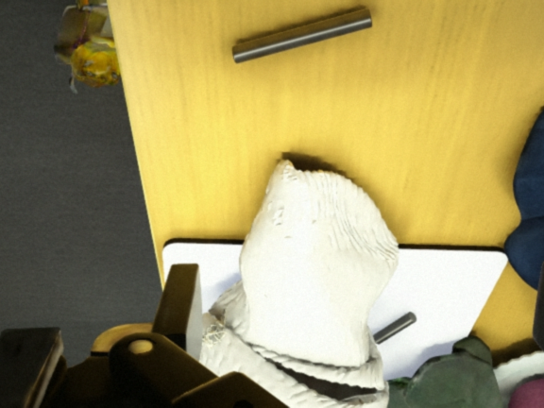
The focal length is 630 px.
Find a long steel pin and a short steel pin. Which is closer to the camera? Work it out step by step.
Long steel pin: pixel (337, 23), depth ≈ 25.8 cm
Short steel pin: pixel (386, 331), depth ≈ 41.3 cm
Depths: 25.8 < 41.3
Closer to the camera: long steel pin
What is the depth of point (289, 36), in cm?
26.3
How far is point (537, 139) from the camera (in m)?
0.29
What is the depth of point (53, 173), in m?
1.35
